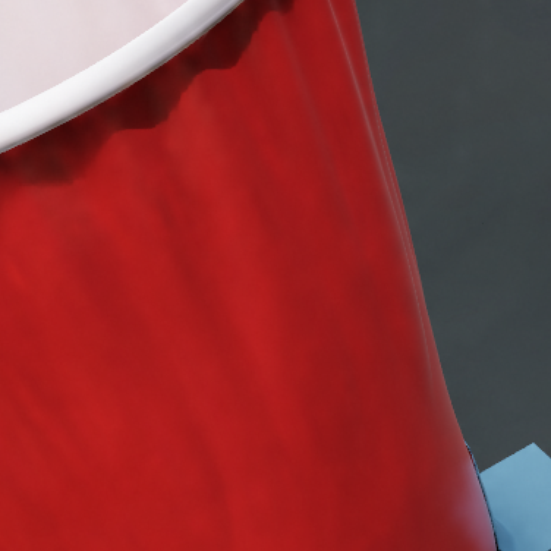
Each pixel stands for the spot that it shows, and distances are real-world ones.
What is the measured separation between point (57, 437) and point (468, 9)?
223mm

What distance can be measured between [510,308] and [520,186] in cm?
3.5

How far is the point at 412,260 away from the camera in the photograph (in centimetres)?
48.1

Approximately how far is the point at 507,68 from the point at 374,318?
17.3cm

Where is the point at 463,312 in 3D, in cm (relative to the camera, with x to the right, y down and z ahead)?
(2.8, 0.6, 57.0)

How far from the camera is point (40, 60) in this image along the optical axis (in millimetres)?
513

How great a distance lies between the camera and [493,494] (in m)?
0.53

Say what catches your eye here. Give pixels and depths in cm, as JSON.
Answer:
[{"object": "red cup", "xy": [175, 336], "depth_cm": 44.3}]

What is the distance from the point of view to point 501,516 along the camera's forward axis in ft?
1.71

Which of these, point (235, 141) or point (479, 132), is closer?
point (235, 141)

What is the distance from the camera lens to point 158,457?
1.479 ft

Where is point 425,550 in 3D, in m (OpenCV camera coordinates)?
(0.019, 0.035, 0.483)

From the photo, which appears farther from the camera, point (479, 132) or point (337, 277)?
point (479, 132)

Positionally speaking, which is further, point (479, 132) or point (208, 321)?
point (479, 132)

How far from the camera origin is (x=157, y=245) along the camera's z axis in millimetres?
435

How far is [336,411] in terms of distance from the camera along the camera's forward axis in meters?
0.46

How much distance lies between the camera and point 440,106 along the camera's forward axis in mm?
627
